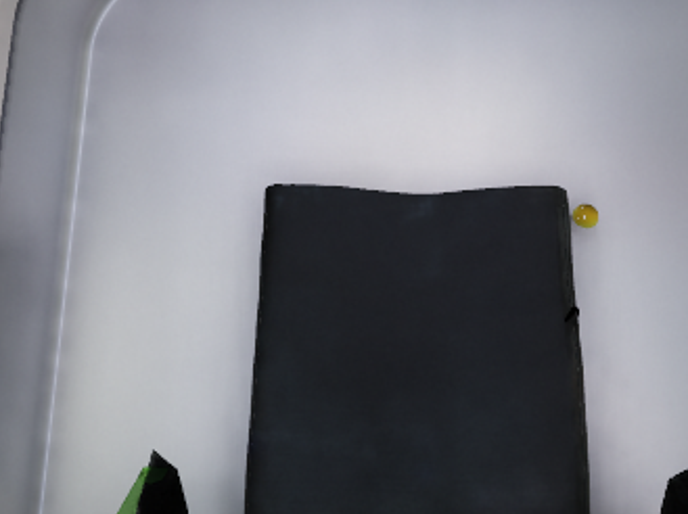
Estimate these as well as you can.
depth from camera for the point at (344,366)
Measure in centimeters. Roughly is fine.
Around 21 cm
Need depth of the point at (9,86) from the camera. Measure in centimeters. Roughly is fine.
Around 23 cm
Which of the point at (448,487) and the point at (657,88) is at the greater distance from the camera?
The point at (657,88)
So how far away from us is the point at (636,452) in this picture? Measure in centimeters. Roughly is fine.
Around 22 cm
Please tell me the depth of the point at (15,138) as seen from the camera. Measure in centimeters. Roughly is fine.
Around 23 cm
